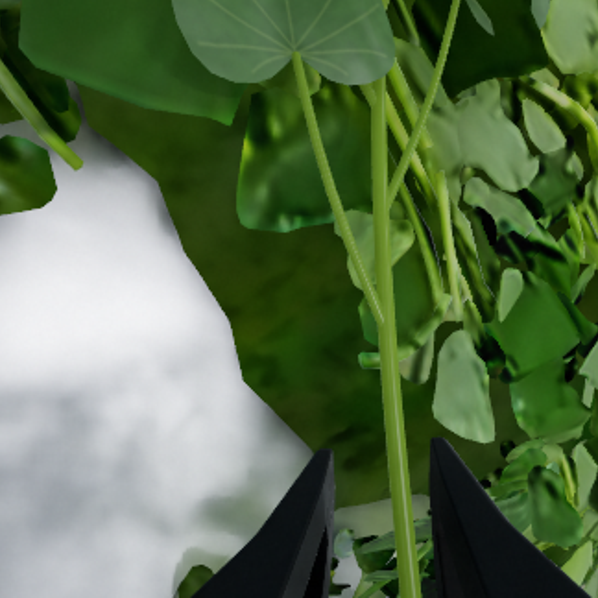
You point straight at the point at (298, 146) after moving 1 in left and 2 in up.
Lining the jaws up with the point at (80, 76) requires a translation of 3 in left and 3 in up.
The z-distance from the camera to the point at (298, 146) is 6 in.
The camera sees the point at (80, 76) at a depth of 5 in.
